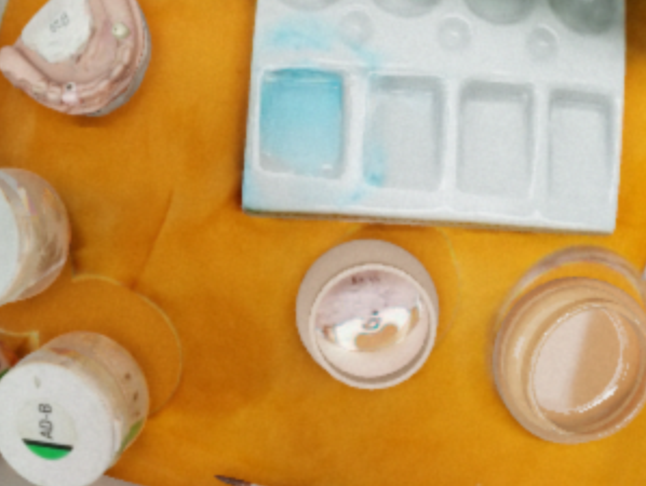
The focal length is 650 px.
(1) Compute the depth of the white palette at <517, 72> in camera coordinates. I need it in inches. Leave out the unit.
Solution: 10.3
(2) What distance is the pink dental model at <91, 52> from the camera at, in inches? Leave out the unit.
Solution: 10.0
(3) depth of the round glass jar at <569, 348>
I need it in inches. Leave out the unit.
Solution: 11.2
(4) If you stretched a string from pixel <115, 210> straight to the round glass jar at <569, 348>, how long would it be, in inches? Leave out the unit.
Solution: 8.6
(5) What distance is pixel <135, 65> from the camera at, in inches? Leave out the unit.
Solution: 10.1
(6) Pixel <331, 135> is how far from the camera, in inches? Leave out the unit.
Solution: 10.6
